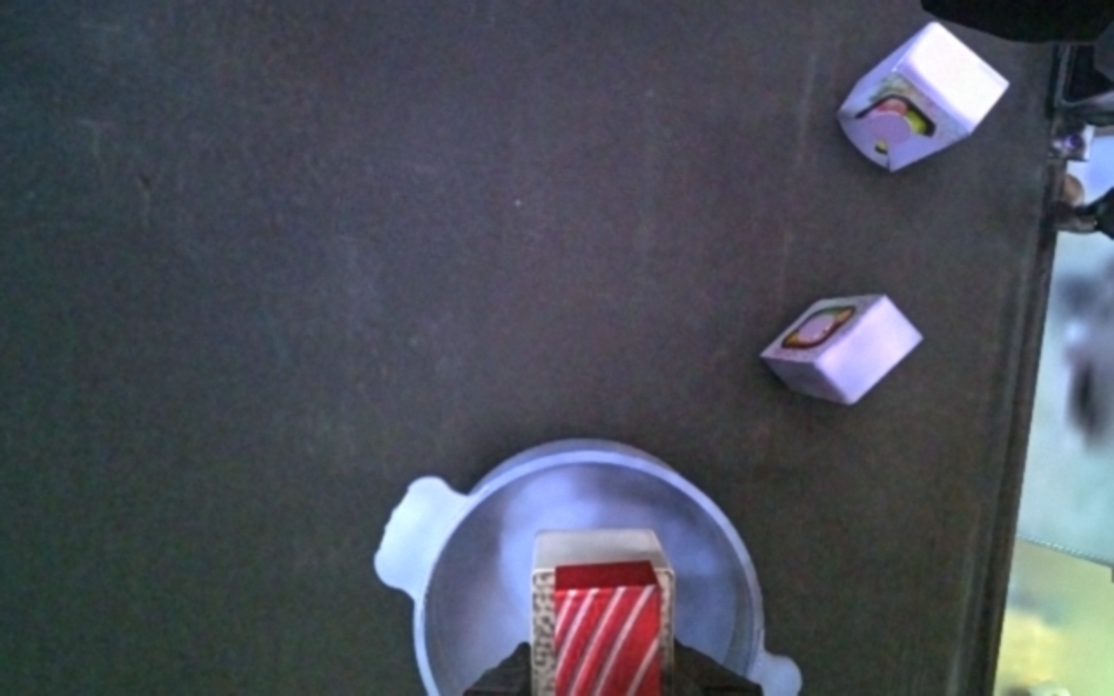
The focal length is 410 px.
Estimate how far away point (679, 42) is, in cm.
18.4
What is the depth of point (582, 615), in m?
0.095
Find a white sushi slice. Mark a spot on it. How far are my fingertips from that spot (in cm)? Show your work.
Where the fingertips would meet: pixel (596, 650), depth ≈ 12.4 cm
White sushi slice: pixel (883, 126), depth ≈ 16.7 cm
Forward = object depth - fingertip depth = 16.7 - 12.4 = 4.3 cm
Right of the fingertips ≈ 12.1 cm
Down from the fingertips ≈ -18.2 cm
Total distance = √(forward² + right² + down²) = √(4.3² + 12.1² + (-18.2)²) = 22.3 cm
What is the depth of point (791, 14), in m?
0.184
